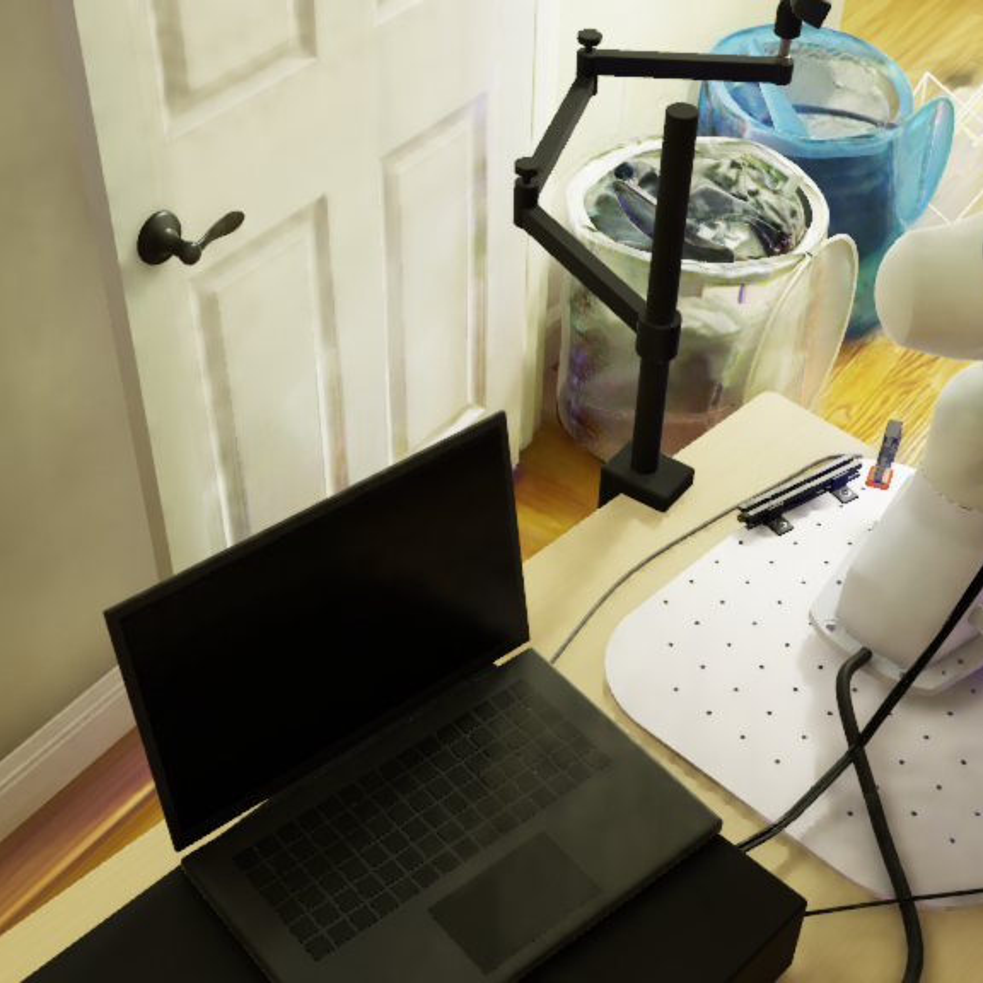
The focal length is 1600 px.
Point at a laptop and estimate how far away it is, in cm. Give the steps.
Position in the image: (434, 833)
Edges: (262, 972), (639, 744)
Span in pixels = sqrt((639 - 262)**2 + (972 - 744)**2) = 441 px
Physical span ~ 33.8 cm
Depth = focal length * physical span / span in pixels = 1600 * 33.8 / 441 = 122.6 cm
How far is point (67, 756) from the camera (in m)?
2.359
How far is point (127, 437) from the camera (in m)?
2.182
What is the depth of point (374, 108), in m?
2.098
